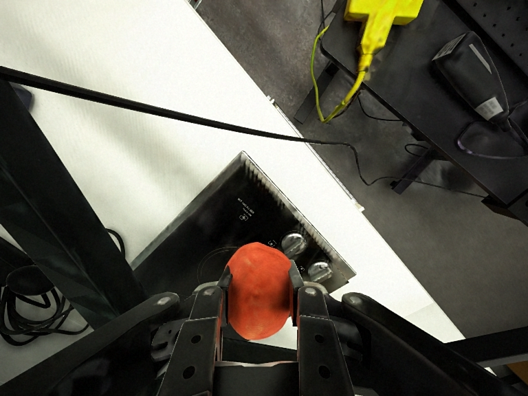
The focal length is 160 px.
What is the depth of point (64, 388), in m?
0.042
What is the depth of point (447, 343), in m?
0.236
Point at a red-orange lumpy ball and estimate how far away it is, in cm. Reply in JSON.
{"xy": [256, 301], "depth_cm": 8.7}
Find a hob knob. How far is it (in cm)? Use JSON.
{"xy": [290, 241], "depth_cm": 27.0}
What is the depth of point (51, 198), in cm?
8.9
